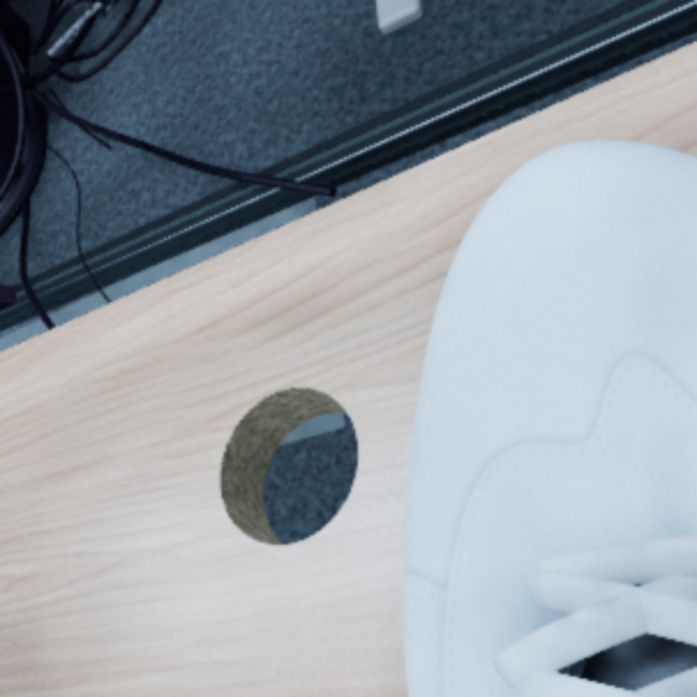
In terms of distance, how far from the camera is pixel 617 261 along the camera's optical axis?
0.15 m

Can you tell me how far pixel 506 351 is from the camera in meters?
0.15

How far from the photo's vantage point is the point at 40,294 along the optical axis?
49.86 inches

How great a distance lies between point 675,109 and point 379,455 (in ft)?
0.40

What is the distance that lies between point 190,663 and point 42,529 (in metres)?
0.09

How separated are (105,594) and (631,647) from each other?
0.19 metres

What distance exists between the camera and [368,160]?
41.73 inches

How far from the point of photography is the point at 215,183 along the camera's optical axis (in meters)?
1.23

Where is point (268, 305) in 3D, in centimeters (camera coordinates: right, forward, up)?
(-2.8, 27.0, 1.3)

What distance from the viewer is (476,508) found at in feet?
0.46

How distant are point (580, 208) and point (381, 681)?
4.94 inches

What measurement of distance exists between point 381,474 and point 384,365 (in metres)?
0.03

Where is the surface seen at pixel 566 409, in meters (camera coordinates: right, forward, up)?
(0.037, 0.141, -0.011)

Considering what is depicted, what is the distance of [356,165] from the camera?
1.06m

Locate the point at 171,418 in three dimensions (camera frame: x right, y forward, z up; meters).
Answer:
(-0.062, 0.272, -0.025)

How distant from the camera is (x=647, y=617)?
4.43 inches

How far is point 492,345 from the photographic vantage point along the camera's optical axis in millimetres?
157
